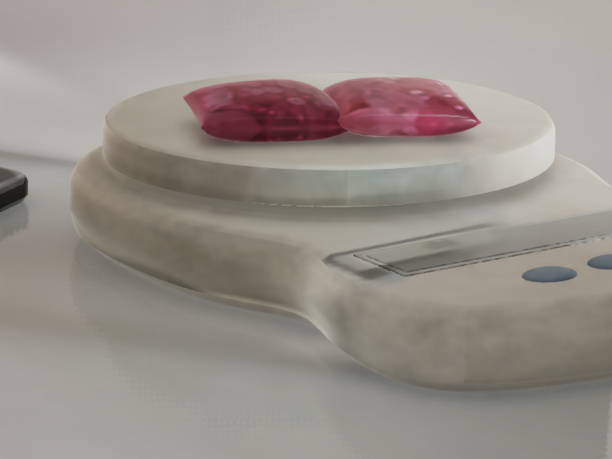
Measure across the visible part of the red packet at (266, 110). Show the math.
True size ≈ 4.4 cm
Edge pixels: (191, 110), (339, 110)
Size in the image = 339 - 191 = 148 px
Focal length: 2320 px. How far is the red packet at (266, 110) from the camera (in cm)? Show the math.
Distance from the camera = focal length · true size / size in the image = 2320 · 4.4 / 148 = 69.0 cm
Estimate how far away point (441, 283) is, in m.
0.59
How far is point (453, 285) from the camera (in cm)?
58.9
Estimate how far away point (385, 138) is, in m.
0.68
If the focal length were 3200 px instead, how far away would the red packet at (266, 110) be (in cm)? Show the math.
Distance from the camera = focal length · true size / size in the image = 3200 · 4.4 / 148 = 95.1 cm
